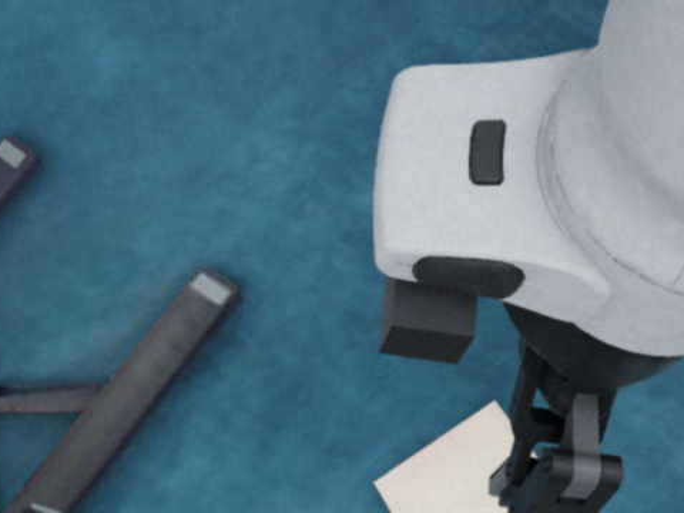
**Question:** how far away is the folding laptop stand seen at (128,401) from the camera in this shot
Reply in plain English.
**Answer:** Maybe 30.5 inches.

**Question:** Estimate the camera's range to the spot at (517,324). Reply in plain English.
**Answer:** Looks like 17.2 inches.

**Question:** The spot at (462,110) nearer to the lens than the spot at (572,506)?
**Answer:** yes

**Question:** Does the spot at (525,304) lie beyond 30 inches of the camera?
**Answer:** no

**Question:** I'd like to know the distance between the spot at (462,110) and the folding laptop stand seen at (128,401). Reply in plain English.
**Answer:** Straight line: 17.3 inches.

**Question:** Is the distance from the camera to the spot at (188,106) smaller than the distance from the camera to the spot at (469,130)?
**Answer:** no

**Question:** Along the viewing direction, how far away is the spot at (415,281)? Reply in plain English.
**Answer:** Depth: 15.3 inches.

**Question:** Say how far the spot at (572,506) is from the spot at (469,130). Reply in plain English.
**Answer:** About 5.9 inches apart.

